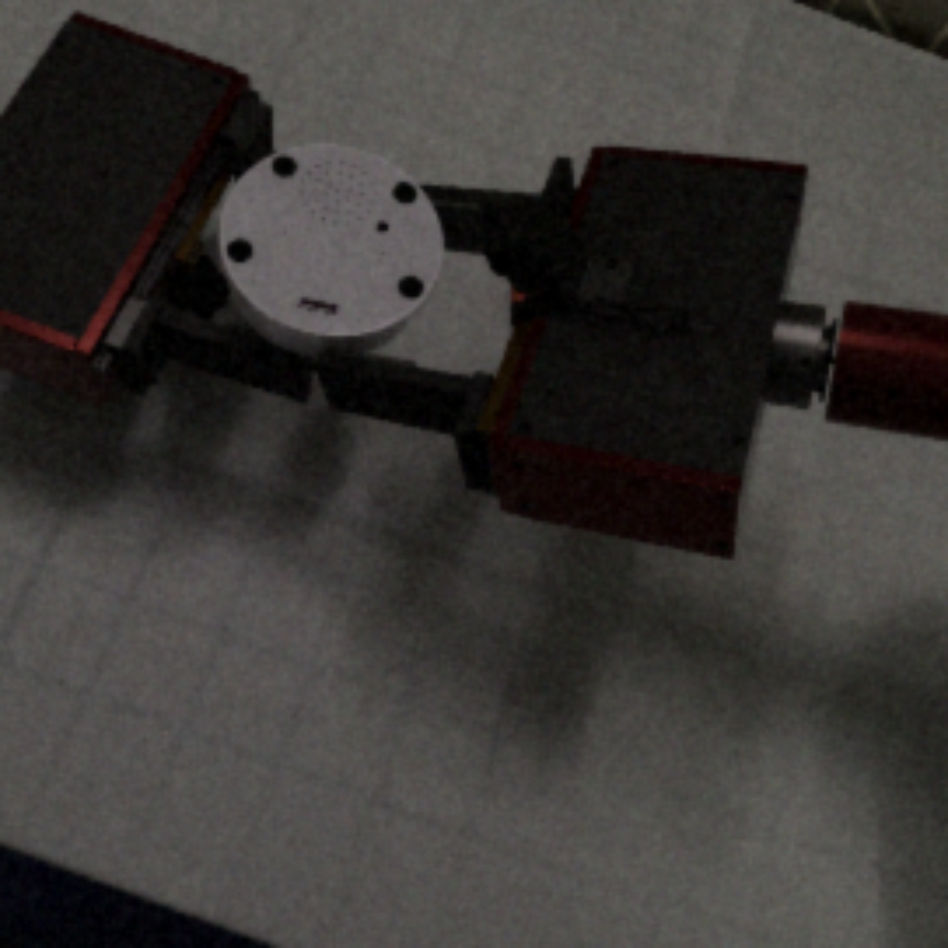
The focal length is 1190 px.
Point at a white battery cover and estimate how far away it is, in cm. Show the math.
Location: (278, 281)
Edge pixels: (259, 263), (387, 290)
Size in pixels = √((387 - 259)² + (290 - 263)²) = 131 px
Physical size ≈ 4.9 cm
Depth = focal length · physical size / size in pixels = 1190 · 4.9 / 131 = 44.5 cm
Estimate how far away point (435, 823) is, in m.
0.501
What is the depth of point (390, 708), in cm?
51.8
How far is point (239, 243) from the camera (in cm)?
44.5
